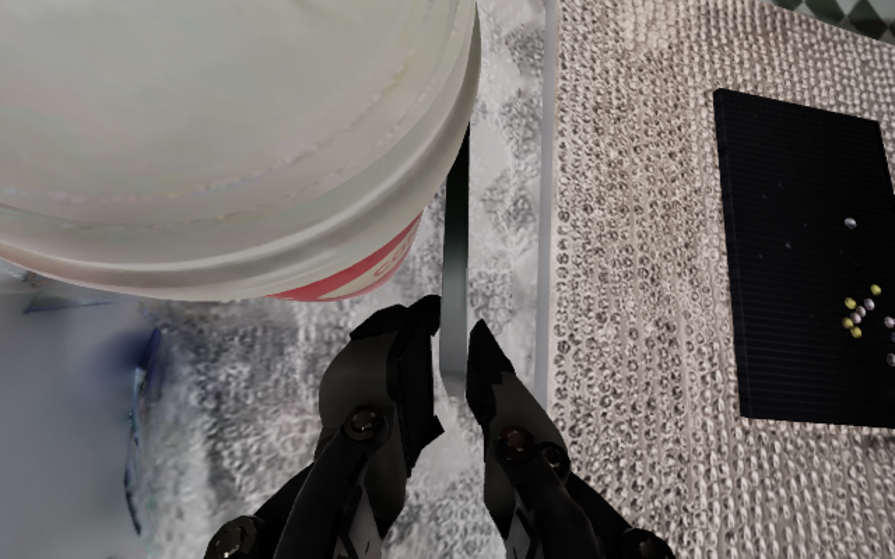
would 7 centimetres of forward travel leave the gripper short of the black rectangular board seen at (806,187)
yes
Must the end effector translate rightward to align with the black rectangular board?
yes
